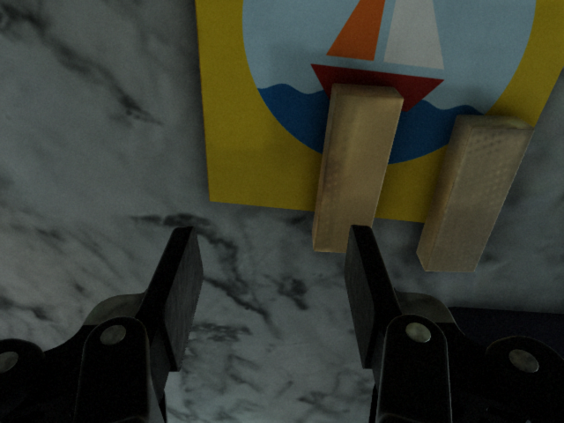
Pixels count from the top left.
<question>Estimate depth: the spot at pixel (311, 155). I need it in millimeters.</question>
<answer>161 mm</answer>
<question>Could you check if the wooden block @ (361, 119) is closer to the camera than 300 mm? (Y/N)</question>
<answer>Y</answer>
<question>Distance of the wooden block @ (361, 119) relative to the spot at pixel (9, 407) in millimeters?</question>
<answer>127 mm</answer>
<question>Find the difference in distance from the camera, the spot at pixel (446, 202) versus the spot at pixel (169, 367). I need it in millimeters.</question>
<answer>69 mm</answer>
<question>Determine whether the spot at pixel (329, 83) or the spot at pixel (110, 329) is closer to the camera.</question>
<answer>The spot at pixel (110, 329)</answer>
<question>does the spot at pixel (9, 407) exceed 100 mm in distance from the camera
(Y/N)</question>
<answer>N</answer>
